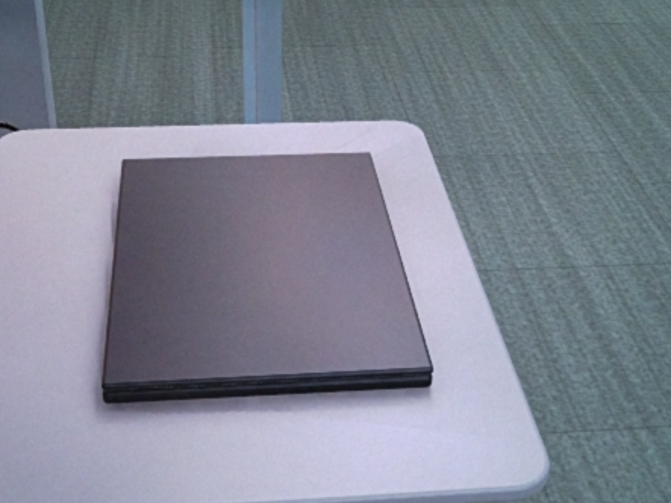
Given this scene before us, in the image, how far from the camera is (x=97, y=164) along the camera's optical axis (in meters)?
1.05

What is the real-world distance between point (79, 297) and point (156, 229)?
0.09 meters

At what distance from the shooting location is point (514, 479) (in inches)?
28.57

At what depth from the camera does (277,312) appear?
32.91 inches

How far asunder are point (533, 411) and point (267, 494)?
1.36 meters

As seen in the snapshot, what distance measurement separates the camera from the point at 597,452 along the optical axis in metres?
1.92

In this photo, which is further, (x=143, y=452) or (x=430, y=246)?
(x=430, y=246)

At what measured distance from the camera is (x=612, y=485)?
185.7 cm

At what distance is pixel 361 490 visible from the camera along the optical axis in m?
0.71

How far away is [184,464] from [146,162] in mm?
371

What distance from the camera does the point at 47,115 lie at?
7.982ft

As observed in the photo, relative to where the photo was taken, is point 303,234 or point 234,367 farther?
point 303,234

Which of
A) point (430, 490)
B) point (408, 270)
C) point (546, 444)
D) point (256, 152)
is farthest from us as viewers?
point (546, 444)

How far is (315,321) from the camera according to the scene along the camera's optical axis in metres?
0.83

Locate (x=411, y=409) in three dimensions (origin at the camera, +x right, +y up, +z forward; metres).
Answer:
(0.052, -0.109, 0.779)

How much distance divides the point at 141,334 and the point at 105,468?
11.9 centimetres

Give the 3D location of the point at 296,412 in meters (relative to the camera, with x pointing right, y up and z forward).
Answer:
(-0.027, -0.111, 0.773)
